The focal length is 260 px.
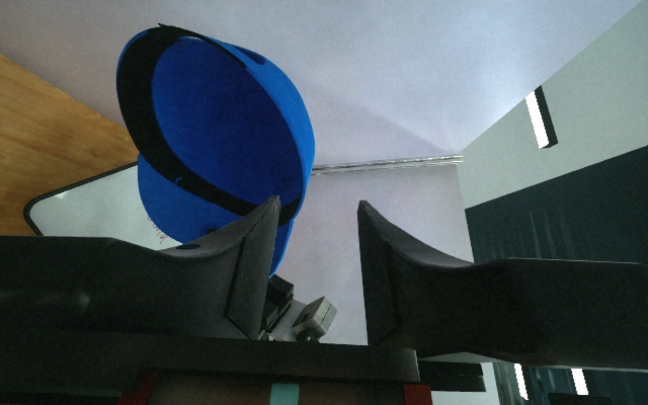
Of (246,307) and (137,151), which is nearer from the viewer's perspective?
(246,307)

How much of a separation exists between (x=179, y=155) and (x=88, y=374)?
0.301 metres

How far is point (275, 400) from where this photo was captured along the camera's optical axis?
0.026 m

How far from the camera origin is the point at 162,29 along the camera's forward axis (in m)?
0.168

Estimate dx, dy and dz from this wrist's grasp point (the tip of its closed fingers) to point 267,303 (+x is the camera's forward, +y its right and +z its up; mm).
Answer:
(155, -62, -119)

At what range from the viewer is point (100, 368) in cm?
2.6

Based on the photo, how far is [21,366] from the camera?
0.026 m

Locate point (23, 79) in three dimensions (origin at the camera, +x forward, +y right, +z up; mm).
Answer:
(405, -467, 191)

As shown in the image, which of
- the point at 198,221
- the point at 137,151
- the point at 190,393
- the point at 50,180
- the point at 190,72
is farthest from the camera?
the point at 137,151

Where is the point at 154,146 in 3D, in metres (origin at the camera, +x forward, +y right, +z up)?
(0.266, -0.173, 0.057)

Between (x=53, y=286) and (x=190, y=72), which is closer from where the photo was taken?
(x=53, y=286)

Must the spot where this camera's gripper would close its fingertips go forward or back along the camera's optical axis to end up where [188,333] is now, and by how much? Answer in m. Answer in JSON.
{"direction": "back", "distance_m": 0.088}

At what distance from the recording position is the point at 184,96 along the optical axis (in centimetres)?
26.7

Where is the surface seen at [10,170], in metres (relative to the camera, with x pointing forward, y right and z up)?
(0.380, -0.457, 0.047)

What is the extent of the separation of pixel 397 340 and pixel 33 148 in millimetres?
599

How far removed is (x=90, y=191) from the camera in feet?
1.318

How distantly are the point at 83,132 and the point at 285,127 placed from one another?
469 mm

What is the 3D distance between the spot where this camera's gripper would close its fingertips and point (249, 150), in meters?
0.203

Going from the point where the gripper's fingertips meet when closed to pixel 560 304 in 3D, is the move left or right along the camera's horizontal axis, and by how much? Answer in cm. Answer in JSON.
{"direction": "right", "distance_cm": 3.1}

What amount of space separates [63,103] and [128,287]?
2.094 feet

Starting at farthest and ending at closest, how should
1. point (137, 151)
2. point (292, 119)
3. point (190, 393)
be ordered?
point (137, 151) → point (292, 119) → point (190, 393)

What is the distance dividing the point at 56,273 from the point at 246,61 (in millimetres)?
168

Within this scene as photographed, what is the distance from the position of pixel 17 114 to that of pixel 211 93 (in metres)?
0.362

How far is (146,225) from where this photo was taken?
0.498m

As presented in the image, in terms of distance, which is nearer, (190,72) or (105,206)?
(190,72)

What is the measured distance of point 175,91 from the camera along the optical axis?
258 mm

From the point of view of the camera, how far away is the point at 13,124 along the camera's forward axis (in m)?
0.388
